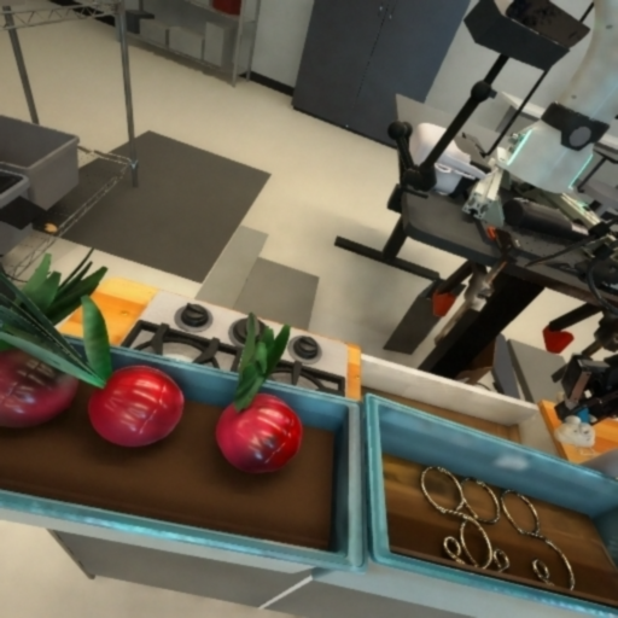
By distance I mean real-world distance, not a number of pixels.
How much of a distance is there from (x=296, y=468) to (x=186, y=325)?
0.953 feet

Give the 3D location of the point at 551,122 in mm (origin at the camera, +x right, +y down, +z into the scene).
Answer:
(493, -380, 699)

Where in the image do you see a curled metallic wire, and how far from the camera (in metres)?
(571, 581), 0.249 metres

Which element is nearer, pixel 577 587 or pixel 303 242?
pixel 577 587

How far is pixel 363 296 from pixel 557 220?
99.6cm

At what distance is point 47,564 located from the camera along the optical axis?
0.692m

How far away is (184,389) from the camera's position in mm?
247

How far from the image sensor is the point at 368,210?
2.298 meters

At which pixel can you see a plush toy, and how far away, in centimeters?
[575, 429], 44.9 centimeters

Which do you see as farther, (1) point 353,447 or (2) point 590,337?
(2) point 590,337

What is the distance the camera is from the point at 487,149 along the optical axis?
1190 mm

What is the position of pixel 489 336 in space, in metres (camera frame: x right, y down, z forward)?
(0.414, 0.062, 0.789)

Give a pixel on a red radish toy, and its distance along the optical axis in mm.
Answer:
(264, 419), 206 mm

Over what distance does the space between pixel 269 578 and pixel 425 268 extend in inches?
66.66

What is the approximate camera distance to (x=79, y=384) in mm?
237

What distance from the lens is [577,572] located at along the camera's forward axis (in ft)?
0.853

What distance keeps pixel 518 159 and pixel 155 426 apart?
0.874 metres

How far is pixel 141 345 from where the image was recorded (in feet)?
1.343

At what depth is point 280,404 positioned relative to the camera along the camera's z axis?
0.219m

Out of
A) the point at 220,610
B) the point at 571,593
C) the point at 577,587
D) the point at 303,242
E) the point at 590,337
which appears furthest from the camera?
the point at 590,337
